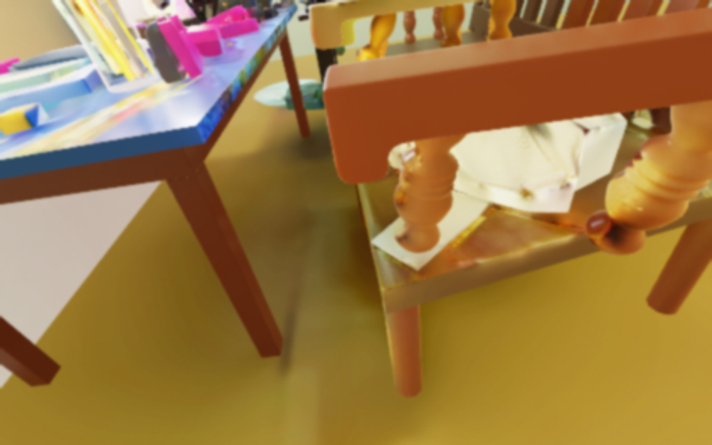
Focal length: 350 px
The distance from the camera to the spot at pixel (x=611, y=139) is 50cm.
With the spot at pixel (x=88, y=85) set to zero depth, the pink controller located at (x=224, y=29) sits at 33cm.
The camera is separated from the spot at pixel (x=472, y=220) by 50cm.
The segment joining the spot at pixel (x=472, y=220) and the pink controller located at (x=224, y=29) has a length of 72cm.
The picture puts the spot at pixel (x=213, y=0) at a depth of 87cm.
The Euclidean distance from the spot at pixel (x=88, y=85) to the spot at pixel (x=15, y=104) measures 8cm.
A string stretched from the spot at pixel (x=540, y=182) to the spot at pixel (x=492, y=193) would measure 6cm.
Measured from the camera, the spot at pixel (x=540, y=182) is 48cm away.
